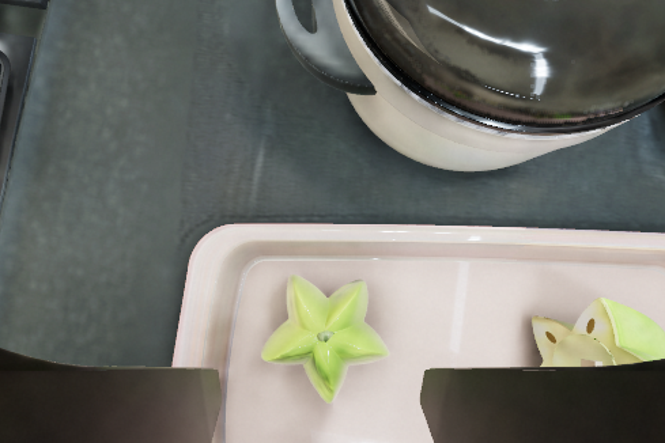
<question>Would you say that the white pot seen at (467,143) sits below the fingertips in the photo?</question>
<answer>No.</answer>
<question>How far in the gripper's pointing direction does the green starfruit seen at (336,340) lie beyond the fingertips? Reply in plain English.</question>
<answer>About 2.2 cm.</answer>
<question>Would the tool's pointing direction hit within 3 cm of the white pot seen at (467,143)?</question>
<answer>no</answer>
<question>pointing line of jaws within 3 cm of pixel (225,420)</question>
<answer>no</answer>
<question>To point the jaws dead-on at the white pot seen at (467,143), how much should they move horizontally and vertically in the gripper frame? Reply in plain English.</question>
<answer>It's 4.5 cm to the right and 5.8 cm up.</answer>
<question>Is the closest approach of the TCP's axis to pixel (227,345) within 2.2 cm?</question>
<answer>no</answer>
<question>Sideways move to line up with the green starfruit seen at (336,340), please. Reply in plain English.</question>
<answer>I'd say 0.6 cm to the right.</answer>
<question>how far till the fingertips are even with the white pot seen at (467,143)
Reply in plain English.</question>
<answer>About 4.0 cm along the axis.</answer>
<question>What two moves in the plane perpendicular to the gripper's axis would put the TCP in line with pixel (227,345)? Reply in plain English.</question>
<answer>The sideways and vertical offset from the gripper's axis to pixel (227,345) is 3.5 cm to the left and 2.2 cm down.</answer>
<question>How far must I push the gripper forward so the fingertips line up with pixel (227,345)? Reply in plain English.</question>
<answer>Roughly 4.4 cm ahead of the tips.</answer>
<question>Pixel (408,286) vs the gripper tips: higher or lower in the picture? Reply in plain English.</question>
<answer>Pixel (408,286) is higher in the picture.</answer>
